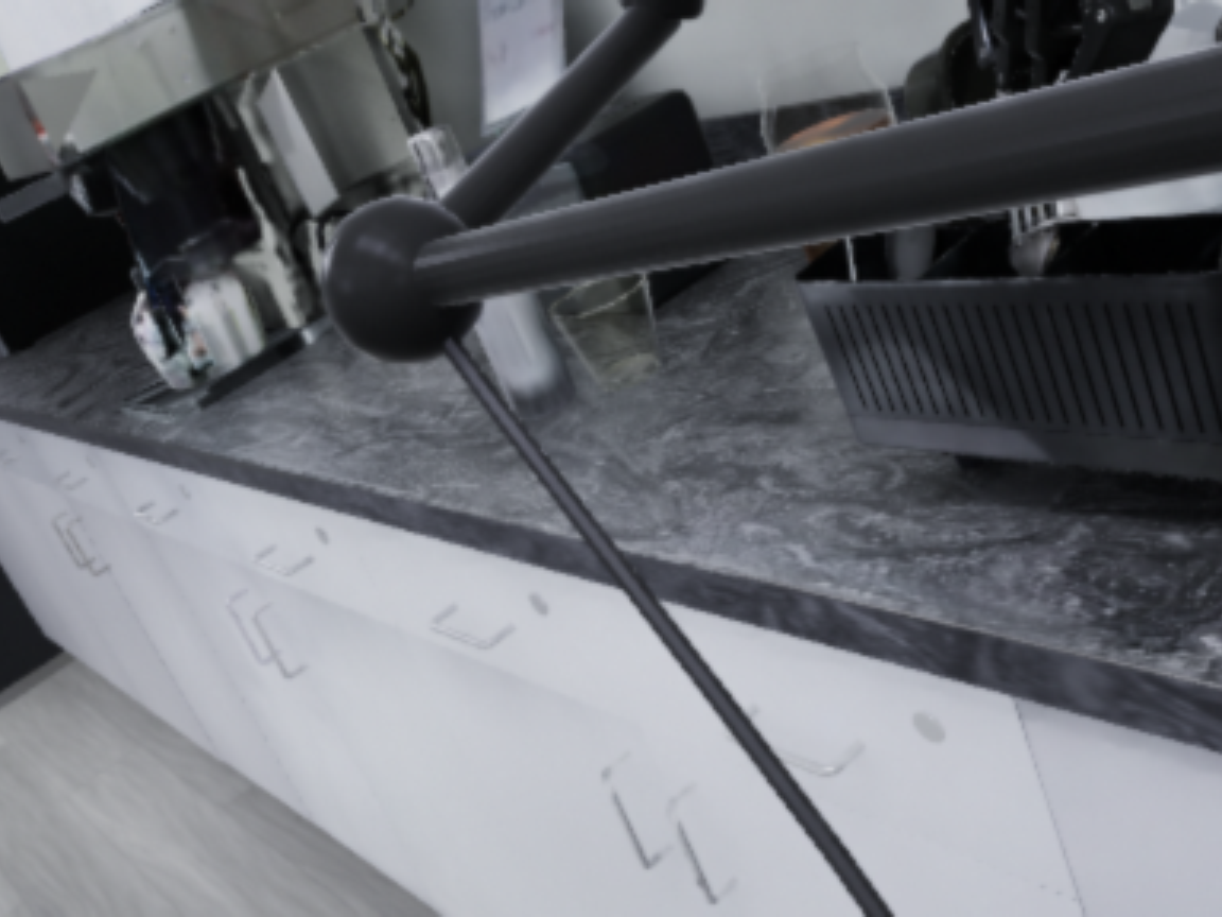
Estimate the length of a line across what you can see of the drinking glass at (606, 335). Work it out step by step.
Real span ≈ 7.7 cm
Endpoints: (566, 342), (655, 327)
Span in pixels = √((655 - 566)² + (342 - 327)²) = 90 px
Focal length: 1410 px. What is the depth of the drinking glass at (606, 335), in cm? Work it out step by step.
Distance = focal length · real span / span in pixels = 1410 · 7.7 / 90 = 120.6 cm
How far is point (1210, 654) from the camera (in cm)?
62.8
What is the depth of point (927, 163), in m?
0.195
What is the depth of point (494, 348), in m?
1.217
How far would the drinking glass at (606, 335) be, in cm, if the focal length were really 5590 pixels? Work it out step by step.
Distance = focal length · real span / span in pixels = 5590 · 7.7 / 90 = 478.3 cm
